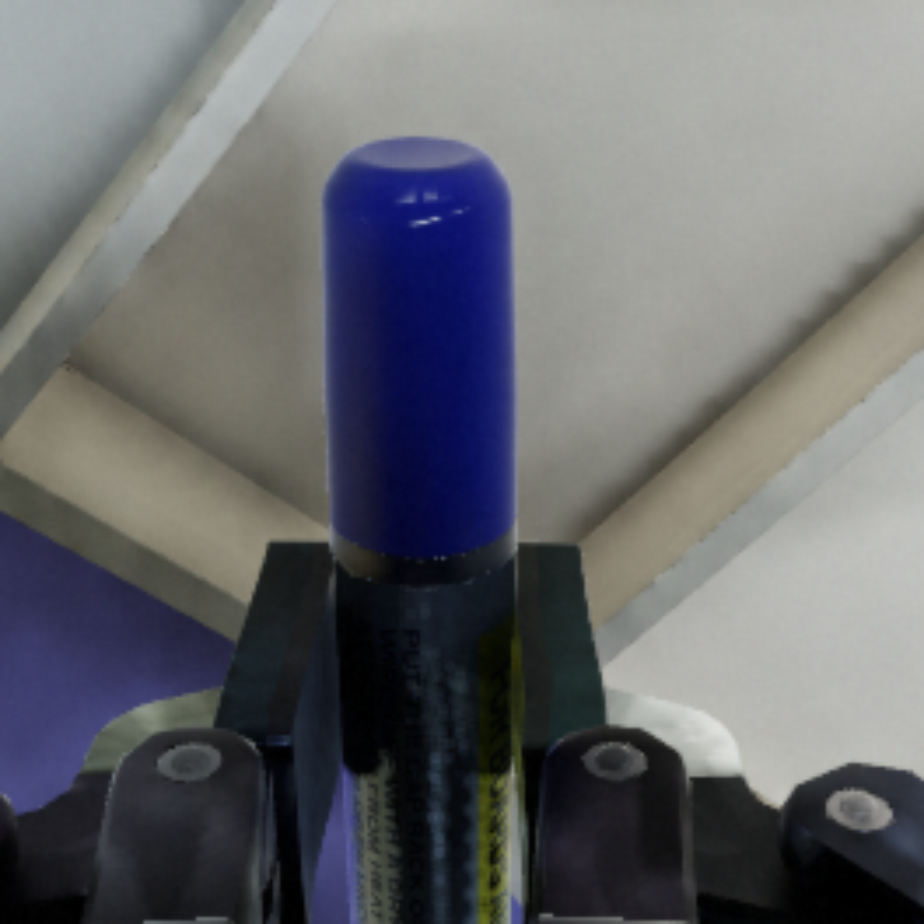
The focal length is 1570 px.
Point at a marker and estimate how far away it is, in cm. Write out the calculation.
Location: (404, 915)
Edge pixels: (343, 763), (510, 763)
Size in pixels = 510 - 343 = 167 px
Physical size ≈ 1.7 cm
Depth = focal length · physical size / size in pixels = 1570 · 1.7 / 167 = 16.0 cm
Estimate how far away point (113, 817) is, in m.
0.120
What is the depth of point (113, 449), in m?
0.218
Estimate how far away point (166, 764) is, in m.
0.125
